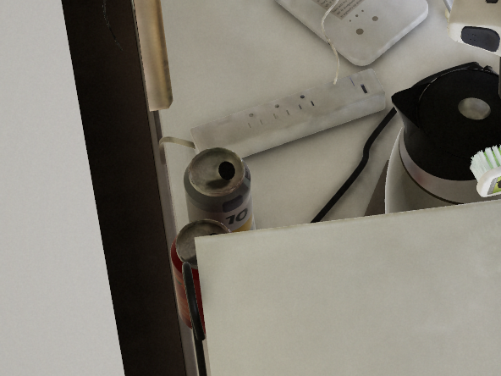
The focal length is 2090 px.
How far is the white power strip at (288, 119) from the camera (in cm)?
218.7
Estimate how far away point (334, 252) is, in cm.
174.2
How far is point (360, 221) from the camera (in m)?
1.759
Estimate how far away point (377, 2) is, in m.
2.267
